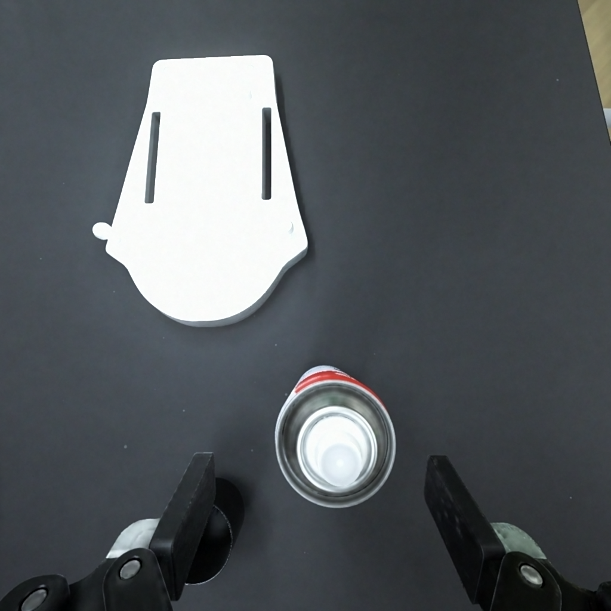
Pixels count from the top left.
### displacement to point [522, 82], fingertip origin, gripper axes
22.4 cm to the right, 24.7 cm up, 24.6 cm forward.

### How much approach distance remains between the fingertips and point [93, 537]?
7.9 cm.

### Give the lateral move that would center the gripper on point [405, 581].
7.5 cm to the right.

### In image terms, is point [93, 537] left of the end effector? Yes or no?
Yes.

